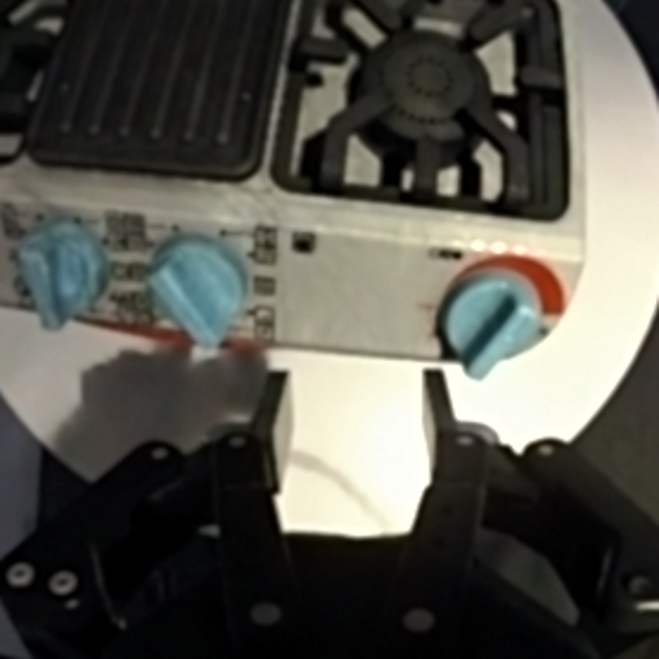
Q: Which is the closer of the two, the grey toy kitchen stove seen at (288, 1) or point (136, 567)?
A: point (136, 567)
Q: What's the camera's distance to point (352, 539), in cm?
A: 11.5 cm
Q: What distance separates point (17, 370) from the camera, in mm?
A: 572 mm
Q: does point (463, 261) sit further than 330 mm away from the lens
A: no
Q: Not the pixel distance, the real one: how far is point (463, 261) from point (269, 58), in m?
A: 0.114 m
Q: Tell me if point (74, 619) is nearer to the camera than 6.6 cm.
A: no
